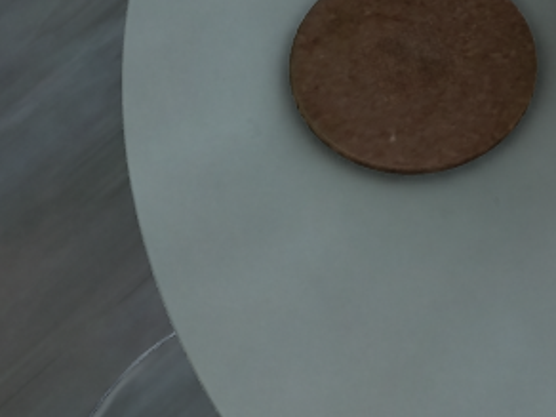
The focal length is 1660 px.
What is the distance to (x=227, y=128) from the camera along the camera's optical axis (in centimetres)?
123.8

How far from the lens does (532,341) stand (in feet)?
3.741

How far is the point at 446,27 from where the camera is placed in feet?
4.107

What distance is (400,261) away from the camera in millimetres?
1176

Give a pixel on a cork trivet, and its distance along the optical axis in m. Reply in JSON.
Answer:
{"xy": [410, 105], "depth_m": 1.224}

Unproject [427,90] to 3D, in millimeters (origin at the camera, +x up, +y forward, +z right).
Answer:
(87, 1228, 110)

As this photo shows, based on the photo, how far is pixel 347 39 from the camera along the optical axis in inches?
49.39

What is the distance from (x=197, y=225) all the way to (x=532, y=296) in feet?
0.802

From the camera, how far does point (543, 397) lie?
1.122m

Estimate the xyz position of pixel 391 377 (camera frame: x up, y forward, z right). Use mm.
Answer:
(-116, 1137, 78)

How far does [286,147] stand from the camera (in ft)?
4.023

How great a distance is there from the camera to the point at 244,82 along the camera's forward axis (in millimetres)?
1255
